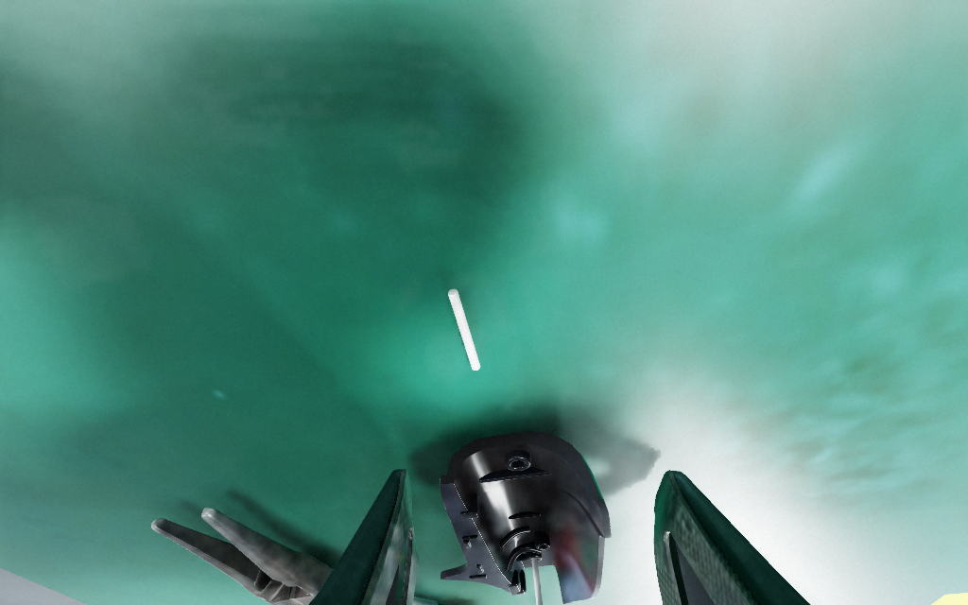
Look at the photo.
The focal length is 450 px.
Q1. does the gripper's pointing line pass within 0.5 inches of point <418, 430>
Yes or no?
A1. No

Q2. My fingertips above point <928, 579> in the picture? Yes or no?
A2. Yes.

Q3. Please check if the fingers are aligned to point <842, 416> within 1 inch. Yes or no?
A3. No

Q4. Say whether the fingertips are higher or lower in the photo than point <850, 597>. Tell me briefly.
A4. The fingertips are higher in the photo.

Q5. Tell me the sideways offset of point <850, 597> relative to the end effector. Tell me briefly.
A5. I'd say 5.5 inches right.

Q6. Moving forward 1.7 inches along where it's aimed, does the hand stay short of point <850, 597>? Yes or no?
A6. No

